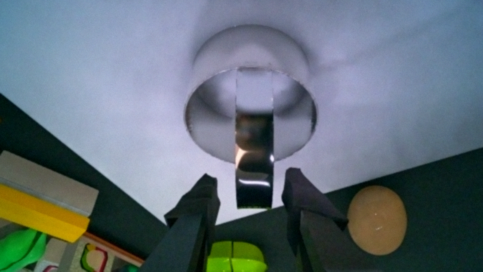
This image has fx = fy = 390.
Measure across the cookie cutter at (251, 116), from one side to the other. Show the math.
Real span ≈ 6.6 cm
Opposite edges: (184, 104), (315, 129)
Apparent span = √((315 - 184)² + (129 - 104)²) = 133 px
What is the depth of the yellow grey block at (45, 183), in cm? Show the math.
Real span ≈ 2.3 cm
Opposite edges: (39, 199), (51, 170)
Apparent span = √((51 - 39)² + (199 - 170)²) = 31 px
Depth = focal length · real span / apparent span = 390 · 2.3 / 31 = 28.9 cm
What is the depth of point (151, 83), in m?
0.212
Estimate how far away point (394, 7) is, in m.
0.179
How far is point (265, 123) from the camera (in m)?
0.145
